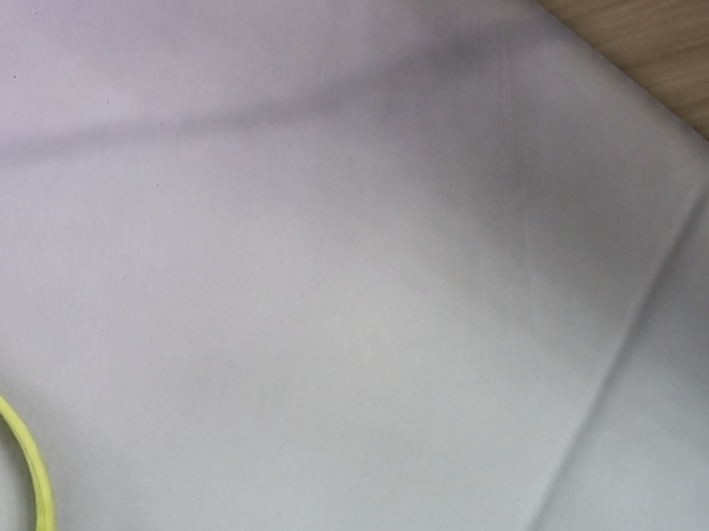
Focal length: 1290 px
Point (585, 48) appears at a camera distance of 31.3 cm.
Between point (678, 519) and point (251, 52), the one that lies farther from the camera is point (678, 519).
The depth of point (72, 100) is 25.6 cm.
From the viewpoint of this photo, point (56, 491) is 25.0 cm away.
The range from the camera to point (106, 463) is 25.5 cm.
